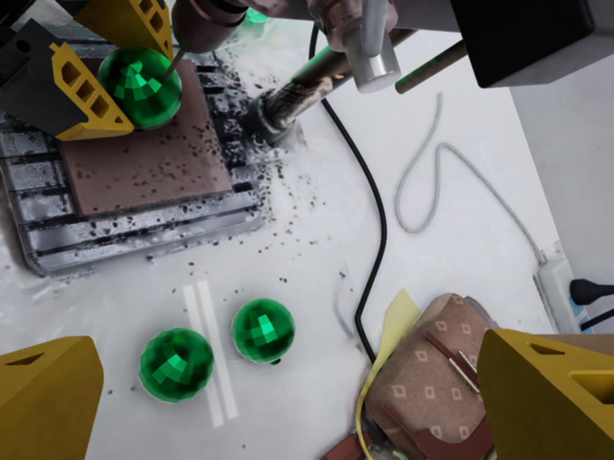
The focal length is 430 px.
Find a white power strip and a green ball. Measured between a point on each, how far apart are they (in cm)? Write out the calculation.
White power strip: pixel (567, 296), depth: about 63.9 cm
Green ball: pixel (165, 373), depth: about 27.4 cm
Difference in the image plane: about 48.1 cm
Depth difference = 63.9 - 27.4 = 36.5 cm
Distance = sqrt(difference in the image plane^2 + depth difference^2) = sqrt(48.1^2 + 36.5^2) = 60.4 cm
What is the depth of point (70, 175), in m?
0.28
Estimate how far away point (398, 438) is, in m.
0.39
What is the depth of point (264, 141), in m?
0.39
